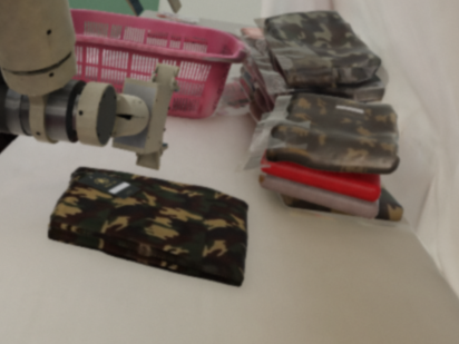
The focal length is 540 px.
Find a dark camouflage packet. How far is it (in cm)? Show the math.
Position in the image: (324, 126)
Endpoints: (264, 125), (397, 142)
Apparent size = √((397 − 264)² + (142 − 125)²) = 134 px
Actual size ≈ 21.4 cm
Depth = focal length × actual size / apparent size = 540 × 21.4 / 134 = 86.2 cm
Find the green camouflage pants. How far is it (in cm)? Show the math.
Position in the image: (95, 198)
Endpoints: (57, 200), (247, 242)
Apparent size = √((247 − 57)² + (242 − 200)²) = 195 px
Actual size ≈ 27.7 cm
Depth = focal length × actual size / apparent size = 540 × 27.7 / 195 = 76.7 cm
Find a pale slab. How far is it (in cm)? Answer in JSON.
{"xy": [344, 203], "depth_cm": 85.9}
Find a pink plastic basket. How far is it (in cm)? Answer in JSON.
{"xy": [230, 50], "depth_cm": 144.4}
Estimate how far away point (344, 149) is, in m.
0.848
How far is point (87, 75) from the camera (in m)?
1.257
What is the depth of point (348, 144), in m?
0.857
